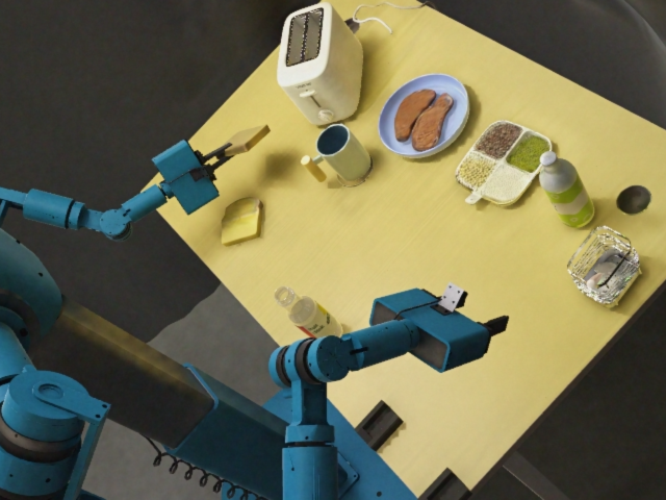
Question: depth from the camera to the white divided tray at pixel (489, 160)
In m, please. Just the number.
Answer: 1.77

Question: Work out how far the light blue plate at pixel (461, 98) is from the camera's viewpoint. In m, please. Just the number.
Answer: 1.90

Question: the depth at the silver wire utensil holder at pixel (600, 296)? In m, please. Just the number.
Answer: 1.48

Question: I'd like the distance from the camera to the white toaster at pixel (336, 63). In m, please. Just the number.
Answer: 1.96

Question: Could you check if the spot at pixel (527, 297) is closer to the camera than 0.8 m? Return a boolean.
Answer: False

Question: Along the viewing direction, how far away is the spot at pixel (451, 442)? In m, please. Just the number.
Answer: 1.56

